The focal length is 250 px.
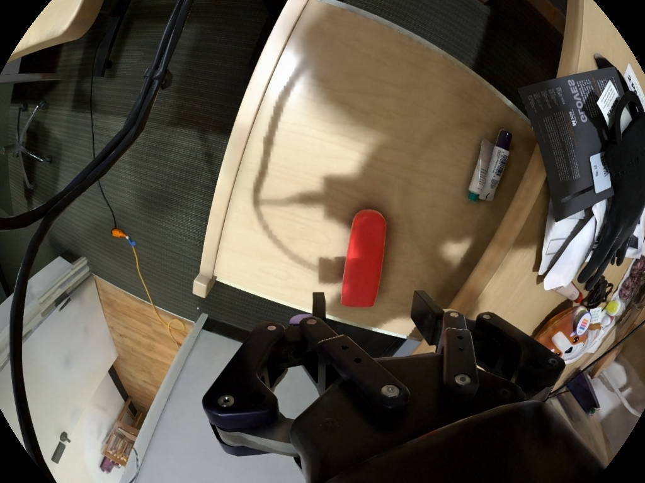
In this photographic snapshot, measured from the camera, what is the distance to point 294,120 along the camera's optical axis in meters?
0.216

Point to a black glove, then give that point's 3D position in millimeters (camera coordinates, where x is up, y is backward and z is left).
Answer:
[606, 244], at (-4, -141, -302)

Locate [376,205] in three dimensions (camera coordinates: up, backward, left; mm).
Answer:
(37, -253, -56)

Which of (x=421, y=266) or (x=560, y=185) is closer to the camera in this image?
(x=560, y=185)

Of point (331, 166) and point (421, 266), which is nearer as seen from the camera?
point (331, 166)

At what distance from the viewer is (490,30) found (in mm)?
605

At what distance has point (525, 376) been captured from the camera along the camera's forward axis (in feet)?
0.211

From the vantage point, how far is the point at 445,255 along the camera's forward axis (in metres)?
0.278

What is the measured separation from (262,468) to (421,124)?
1099mm

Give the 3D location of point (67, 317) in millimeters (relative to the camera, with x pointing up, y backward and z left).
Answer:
(-460, -891, 1532)

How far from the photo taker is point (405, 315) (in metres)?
0.319

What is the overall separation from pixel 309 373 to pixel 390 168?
0.201 meters

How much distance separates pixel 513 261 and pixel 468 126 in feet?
0.476

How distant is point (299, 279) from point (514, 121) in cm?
32.0

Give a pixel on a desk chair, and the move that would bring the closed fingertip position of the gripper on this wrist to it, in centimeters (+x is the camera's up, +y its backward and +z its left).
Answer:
(50,161), offset (51.7, -62.7, 165.8)

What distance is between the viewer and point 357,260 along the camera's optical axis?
25.8 cm

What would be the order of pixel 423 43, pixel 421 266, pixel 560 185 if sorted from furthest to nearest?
pixel 421 266 → pixel 423 43 → pixel 560 185

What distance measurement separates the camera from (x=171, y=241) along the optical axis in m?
1.039

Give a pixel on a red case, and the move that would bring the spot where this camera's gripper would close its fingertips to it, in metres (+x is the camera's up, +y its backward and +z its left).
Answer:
(366, 246), offset (0.035, -0.086, -0.014)

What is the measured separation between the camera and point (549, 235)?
176 mm

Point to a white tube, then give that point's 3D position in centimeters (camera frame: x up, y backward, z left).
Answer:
(479,175), at (7.0, -22.3, -16.5)
